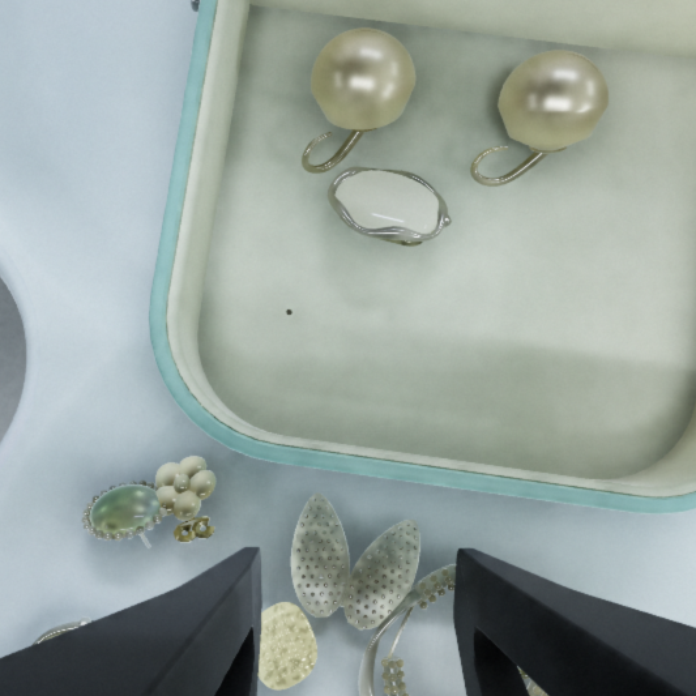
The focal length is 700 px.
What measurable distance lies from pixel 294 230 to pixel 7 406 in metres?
0.338

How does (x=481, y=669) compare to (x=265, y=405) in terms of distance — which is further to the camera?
(x=265, y=405)

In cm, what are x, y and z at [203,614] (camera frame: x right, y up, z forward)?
(-1.5, -2.8, 7.2)

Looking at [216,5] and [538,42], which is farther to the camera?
[538,42]

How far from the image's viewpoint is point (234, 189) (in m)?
0.140

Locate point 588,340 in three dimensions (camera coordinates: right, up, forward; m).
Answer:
(0.047, 0.001, 0.140)

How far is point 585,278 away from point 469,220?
0.026m

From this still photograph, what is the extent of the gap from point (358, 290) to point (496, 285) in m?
0.028

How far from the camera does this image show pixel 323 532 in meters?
0.134

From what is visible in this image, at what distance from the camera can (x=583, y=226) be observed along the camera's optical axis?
143 mm

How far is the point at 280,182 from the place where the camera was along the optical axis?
14.0 cm

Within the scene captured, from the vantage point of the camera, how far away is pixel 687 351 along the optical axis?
0.140 m

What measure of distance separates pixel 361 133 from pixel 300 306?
1.44 inches

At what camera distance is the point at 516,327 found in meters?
0.139

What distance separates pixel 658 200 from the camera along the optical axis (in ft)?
0.473

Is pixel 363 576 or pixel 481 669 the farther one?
pixel 363 576

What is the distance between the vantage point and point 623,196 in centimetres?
14.4
